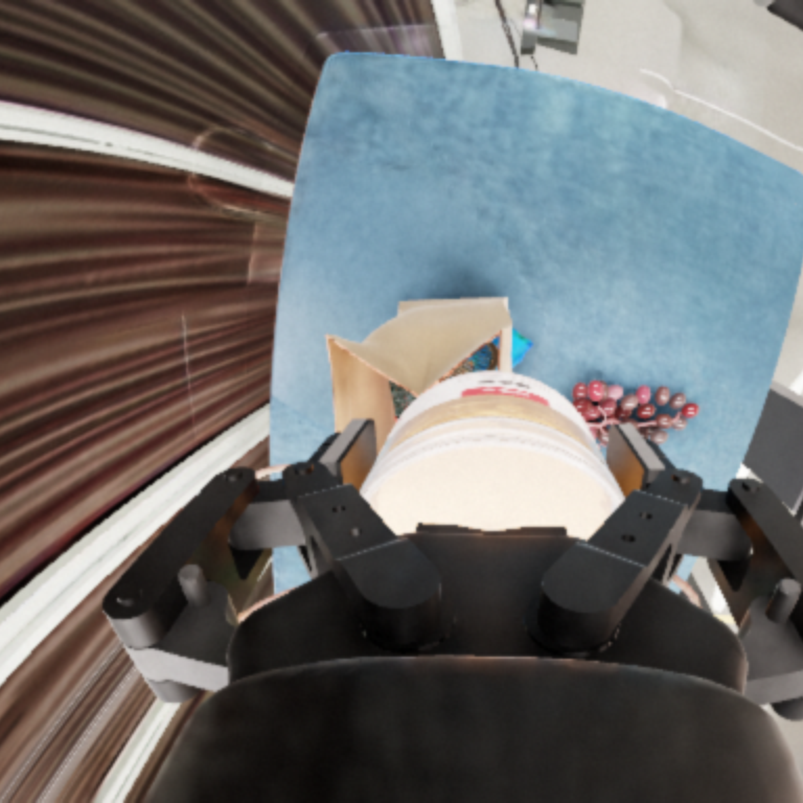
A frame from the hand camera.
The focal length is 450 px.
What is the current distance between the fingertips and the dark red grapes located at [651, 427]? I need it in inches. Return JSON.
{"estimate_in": 14.8}
